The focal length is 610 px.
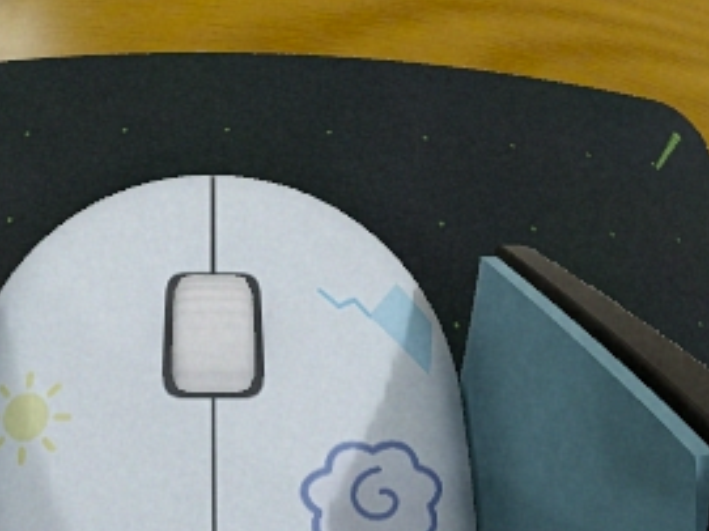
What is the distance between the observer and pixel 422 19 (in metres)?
0.14

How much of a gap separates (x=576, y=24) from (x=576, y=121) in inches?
1.66

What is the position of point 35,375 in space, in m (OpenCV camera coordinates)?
(-0.033, 0.011, 0.056)

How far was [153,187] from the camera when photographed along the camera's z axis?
0.07 m

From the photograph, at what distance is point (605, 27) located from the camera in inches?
6.31

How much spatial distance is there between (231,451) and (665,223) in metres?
0.12

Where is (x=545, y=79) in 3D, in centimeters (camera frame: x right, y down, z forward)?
(4.8, -4.5, 13.9)

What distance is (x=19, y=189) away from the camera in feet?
0.33

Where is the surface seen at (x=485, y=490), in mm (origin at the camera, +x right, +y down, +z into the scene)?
(15, 25, 64)

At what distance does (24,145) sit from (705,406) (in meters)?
0.12

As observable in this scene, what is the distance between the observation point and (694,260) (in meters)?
0.13

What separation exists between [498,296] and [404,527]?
0.03 meters

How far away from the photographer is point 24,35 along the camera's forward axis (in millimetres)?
119

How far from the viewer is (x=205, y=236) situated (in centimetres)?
6.9

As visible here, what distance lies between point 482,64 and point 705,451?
0.12 metres

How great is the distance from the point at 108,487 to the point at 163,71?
0.09m

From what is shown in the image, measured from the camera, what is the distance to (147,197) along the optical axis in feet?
0.24

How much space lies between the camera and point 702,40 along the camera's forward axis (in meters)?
0.17
